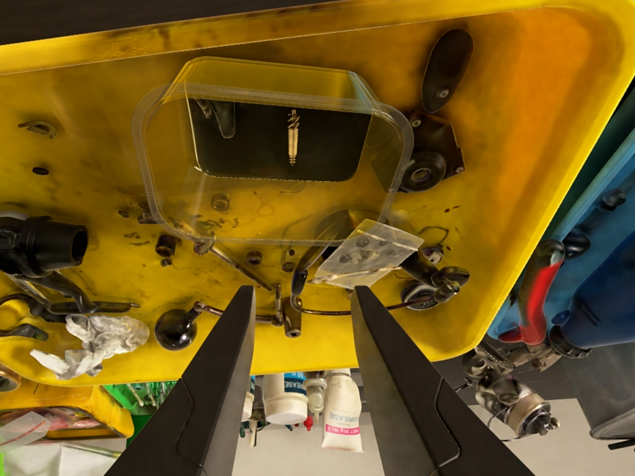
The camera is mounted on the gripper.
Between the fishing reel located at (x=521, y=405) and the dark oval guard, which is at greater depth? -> fishing reel
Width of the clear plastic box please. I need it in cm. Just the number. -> 10.8
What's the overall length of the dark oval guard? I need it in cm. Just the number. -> 3.7
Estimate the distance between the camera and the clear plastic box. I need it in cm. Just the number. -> 20.7
